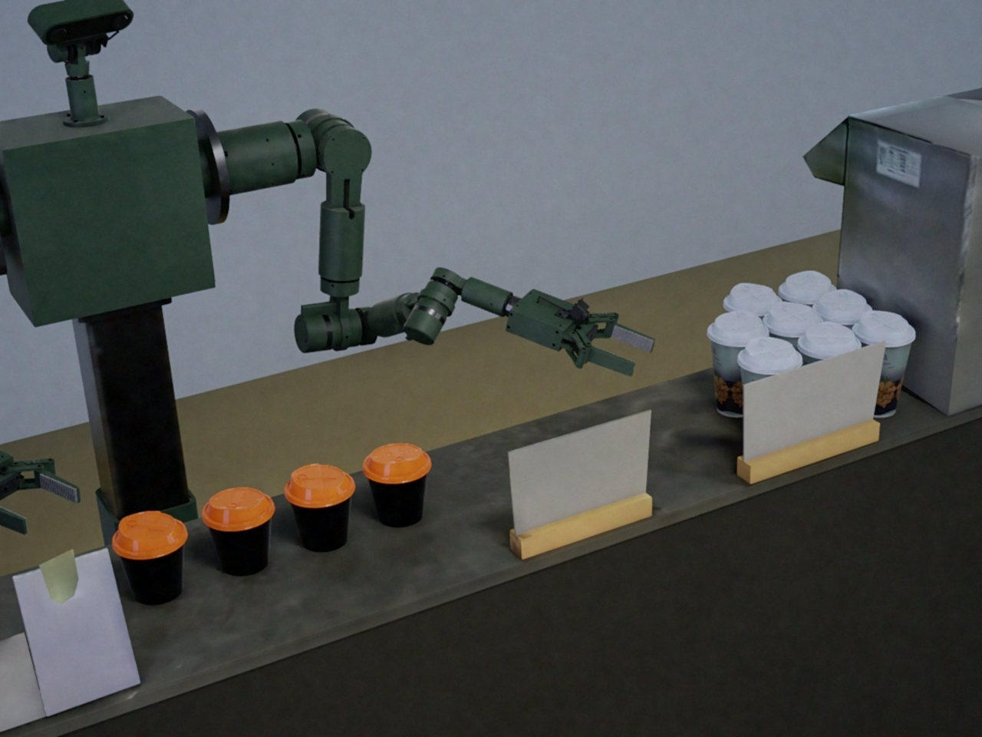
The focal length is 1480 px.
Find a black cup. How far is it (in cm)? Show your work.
Location: (391, 513)
Endpoints: (374, 503), (424, 499)
Size in pixels = √((424 - 374)² + (503 - 499)²) = 50 px
Physical size ≈ 6.9 cm
Depth = focal length × physical size / size in pixels = 1480 × 6.9 / 50 = 204.2 cm
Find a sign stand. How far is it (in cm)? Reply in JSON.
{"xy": [812, 418], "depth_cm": 214.5}
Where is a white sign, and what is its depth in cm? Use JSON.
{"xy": [553, 503], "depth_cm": 196.2}
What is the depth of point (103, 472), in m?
2.55
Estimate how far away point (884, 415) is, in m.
2.27
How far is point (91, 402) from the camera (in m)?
2.49
